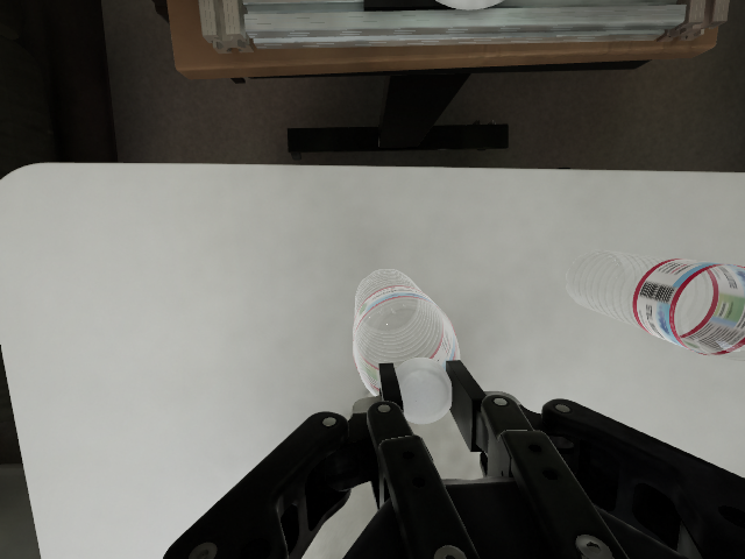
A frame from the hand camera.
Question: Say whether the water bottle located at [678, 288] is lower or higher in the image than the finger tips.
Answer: The water bottle located at [678, 288] is higher in the image.

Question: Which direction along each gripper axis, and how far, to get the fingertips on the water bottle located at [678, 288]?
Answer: You'd move 19.2 cm right, 3.0 cm up and 6.9 cm forward.

